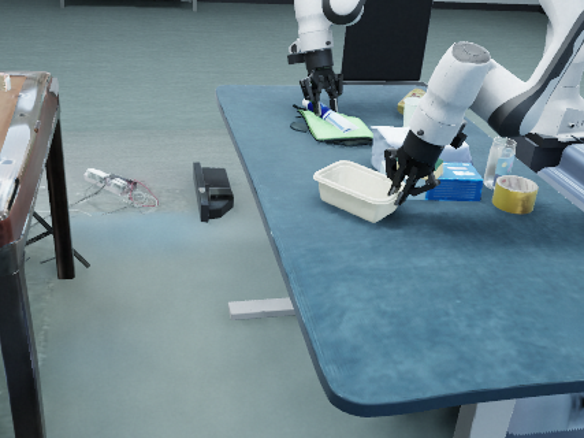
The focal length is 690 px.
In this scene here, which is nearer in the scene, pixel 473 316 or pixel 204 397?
pixel 473 316

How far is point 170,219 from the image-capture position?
2927 millimetres

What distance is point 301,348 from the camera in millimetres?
2229

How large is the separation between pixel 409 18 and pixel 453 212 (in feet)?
6.169

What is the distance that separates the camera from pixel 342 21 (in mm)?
1716

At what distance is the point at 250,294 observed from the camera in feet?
8.122

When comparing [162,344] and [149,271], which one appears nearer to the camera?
[162,344]

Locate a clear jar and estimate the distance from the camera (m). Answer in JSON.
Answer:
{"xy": [497, 159], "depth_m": 1.575}

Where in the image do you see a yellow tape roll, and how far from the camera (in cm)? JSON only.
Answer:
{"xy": [516, 201], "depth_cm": 149.4}

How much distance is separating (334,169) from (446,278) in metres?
0.388

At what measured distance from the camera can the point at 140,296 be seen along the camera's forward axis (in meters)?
2.419

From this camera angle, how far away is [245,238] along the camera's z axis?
2.829 metres

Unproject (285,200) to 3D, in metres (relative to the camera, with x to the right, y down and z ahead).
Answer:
(-0.015, -0.040, 1.484)

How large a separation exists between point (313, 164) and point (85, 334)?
1.026 metres

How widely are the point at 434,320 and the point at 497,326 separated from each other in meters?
0.103

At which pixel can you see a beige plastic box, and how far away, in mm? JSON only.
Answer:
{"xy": [352, 192], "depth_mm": 1401}

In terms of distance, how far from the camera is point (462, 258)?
52.02 inches

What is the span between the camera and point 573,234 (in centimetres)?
144.1

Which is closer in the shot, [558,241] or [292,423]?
[558,241]

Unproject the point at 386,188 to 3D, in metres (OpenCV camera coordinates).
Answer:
(0.202, -0.066, 1.482)
